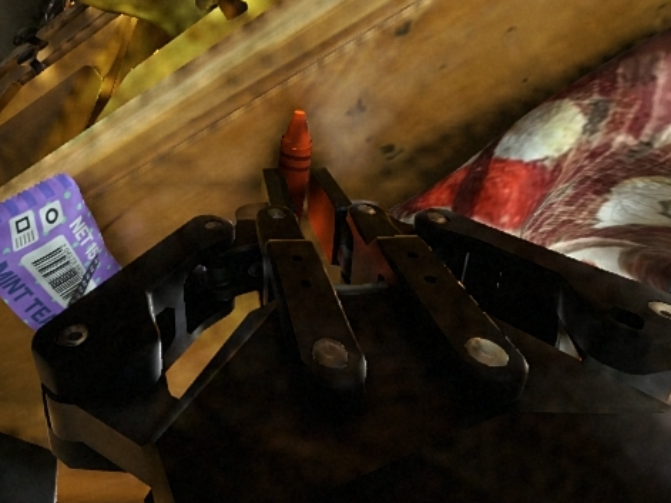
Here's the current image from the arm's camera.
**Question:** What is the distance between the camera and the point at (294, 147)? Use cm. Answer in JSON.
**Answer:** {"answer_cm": 14.9}

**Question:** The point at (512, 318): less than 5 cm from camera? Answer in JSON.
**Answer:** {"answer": false}

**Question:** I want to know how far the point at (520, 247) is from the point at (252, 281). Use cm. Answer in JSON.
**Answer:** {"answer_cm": 6.9}

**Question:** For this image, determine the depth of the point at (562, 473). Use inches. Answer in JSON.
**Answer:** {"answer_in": 1.7}

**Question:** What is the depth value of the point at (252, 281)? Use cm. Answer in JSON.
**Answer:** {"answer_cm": 12.3}

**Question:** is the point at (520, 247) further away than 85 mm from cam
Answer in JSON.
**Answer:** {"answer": true}

